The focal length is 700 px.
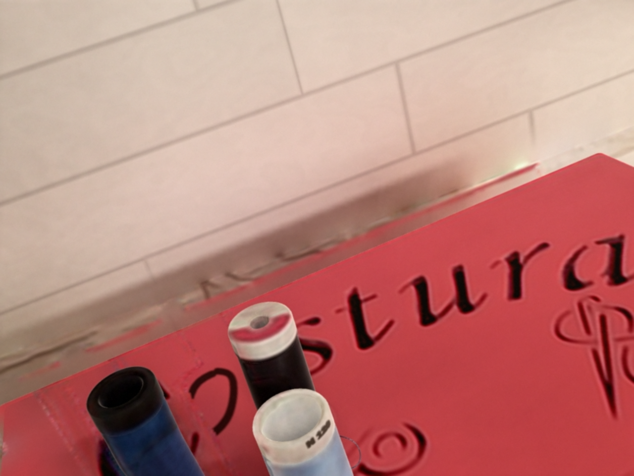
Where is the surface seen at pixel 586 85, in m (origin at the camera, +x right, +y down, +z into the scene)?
(0.162, -0.092, 0.420)

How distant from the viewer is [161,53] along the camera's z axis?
0.335 meters

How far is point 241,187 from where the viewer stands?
0.377 meters

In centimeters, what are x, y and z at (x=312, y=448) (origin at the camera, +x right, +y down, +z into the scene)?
(-0.1, 4.7, 15.4)

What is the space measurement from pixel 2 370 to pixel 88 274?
7.2cm

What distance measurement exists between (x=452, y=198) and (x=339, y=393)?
0.691ft

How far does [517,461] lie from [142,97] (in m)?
0.240

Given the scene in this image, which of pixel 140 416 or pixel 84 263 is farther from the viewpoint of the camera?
pixel 84 263

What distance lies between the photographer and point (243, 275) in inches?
15.80

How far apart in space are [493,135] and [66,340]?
0.271m

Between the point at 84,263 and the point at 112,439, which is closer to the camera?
the point at 112,439

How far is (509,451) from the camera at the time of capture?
0.205 meters

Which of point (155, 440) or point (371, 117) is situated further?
point (371, 117)

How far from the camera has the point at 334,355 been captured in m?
0.261

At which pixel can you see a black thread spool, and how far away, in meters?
(261,333), 0.187 meters

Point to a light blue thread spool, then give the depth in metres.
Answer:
(287, 445), 0.153 metres

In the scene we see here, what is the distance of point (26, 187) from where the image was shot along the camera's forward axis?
13.44 inches

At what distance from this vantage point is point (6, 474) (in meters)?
0.251

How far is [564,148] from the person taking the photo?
0.435 m

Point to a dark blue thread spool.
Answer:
[141,414]
